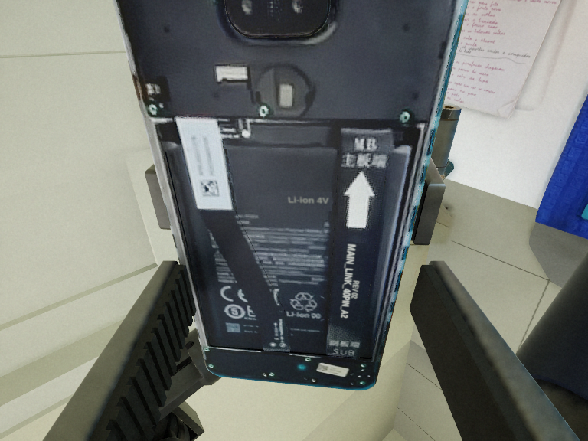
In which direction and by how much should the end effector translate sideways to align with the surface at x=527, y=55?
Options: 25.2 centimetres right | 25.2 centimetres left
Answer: 25.2 centimetres right
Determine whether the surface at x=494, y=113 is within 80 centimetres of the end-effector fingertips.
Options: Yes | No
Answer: Yes
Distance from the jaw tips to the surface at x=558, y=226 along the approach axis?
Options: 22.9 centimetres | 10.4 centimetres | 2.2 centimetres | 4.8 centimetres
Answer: 22.9 centimetres
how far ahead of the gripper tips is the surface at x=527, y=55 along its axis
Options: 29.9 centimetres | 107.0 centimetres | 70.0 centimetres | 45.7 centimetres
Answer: 29.9 centimetres
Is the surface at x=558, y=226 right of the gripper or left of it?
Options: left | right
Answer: right
